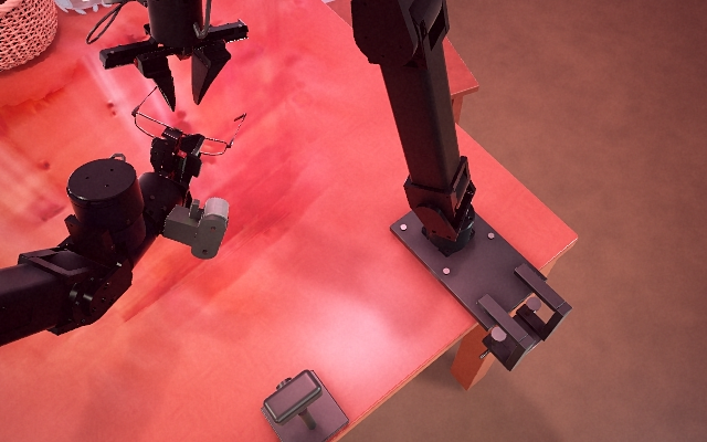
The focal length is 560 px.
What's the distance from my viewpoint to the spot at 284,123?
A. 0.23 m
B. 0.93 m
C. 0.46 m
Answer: B
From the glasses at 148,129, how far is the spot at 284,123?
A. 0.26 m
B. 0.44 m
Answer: A
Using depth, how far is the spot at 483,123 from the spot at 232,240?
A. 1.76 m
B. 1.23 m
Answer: B
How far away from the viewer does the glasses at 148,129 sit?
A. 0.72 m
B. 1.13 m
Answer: A
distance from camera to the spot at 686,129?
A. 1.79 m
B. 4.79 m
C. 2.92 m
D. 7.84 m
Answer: A
